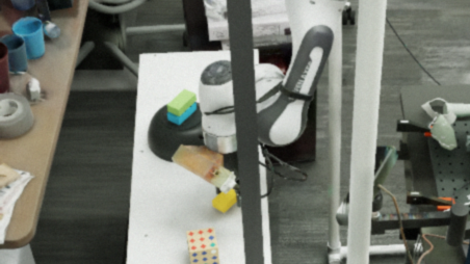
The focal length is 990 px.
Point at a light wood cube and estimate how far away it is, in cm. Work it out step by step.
Pixel: (205, 249)
Edges: (188, 250), (217, 246)
Apparent span = √((217 − 188)² + (250 − 246)²) = 29 px
True span ≈ 5.8 cm
Distance = focal length × true span / apparent span = 990 × 5.8 / 29 = 198.0 cm
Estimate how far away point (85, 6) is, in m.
2.753
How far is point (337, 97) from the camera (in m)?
2.677
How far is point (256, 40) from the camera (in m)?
2.997
